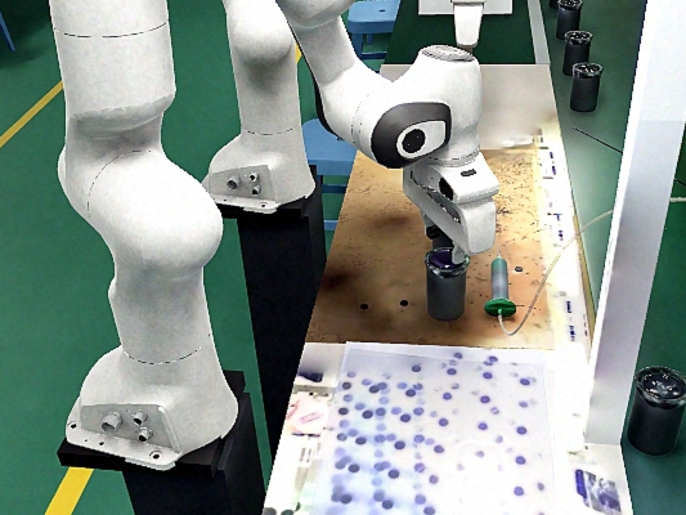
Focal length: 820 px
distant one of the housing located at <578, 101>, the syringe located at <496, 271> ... The housing.
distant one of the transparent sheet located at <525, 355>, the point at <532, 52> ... The point at <532, 52>.
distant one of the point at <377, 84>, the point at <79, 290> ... The point at <79, 290>.
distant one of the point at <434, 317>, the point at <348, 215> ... The point at <348, 215>.
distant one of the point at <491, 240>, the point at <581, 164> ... The point at <581, 164>.
